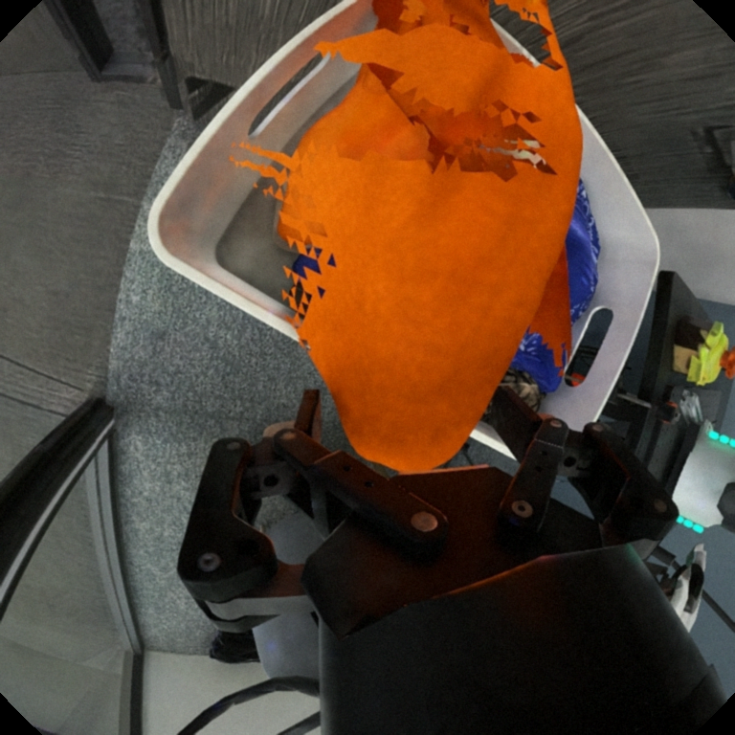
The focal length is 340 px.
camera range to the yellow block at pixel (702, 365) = 11.0 inches.
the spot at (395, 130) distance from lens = 6.9 inches.
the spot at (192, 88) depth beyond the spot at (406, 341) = 15.8 inches.
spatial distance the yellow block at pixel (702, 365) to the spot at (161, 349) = 46.1 inches.
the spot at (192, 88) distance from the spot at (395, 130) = 29.4 inches.
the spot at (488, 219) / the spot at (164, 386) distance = 39.7 inches.
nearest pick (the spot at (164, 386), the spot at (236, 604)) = The spot at (236, 604).
